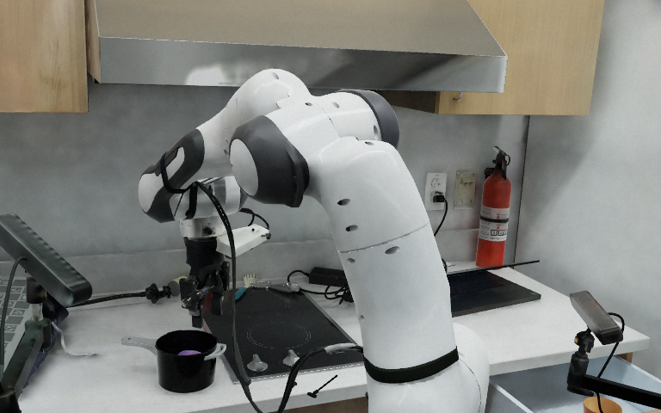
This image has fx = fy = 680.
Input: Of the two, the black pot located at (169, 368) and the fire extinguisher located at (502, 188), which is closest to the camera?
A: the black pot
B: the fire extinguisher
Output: A
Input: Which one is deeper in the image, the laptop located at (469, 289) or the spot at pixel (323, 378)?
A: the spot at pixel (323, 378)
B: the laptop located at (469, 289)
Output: B
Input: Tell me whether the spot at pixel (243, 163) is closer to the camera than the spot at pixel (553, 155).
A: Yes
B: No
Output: A
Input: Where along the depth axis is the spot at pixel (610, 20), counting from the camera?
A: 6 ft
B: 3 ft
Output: A
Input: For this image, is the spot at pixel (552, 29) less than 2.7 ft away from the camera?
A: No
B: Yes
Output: A
